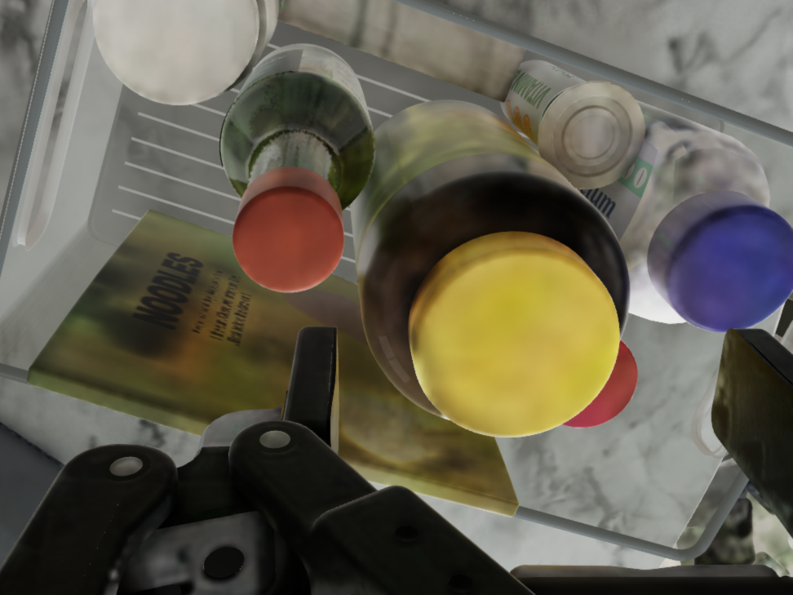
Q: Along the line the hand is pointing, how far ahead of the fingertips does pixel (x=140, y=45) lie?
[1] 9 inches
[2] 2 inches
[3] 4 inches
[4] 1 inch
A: 3
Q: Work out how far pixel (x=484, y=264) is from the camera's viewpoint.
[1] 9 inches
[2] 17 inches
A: 1
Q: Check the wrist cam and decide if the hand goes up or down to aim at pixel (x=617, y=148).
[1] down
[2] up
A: 2
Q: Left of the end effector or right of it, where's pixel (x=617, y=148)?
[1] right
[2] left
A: 1
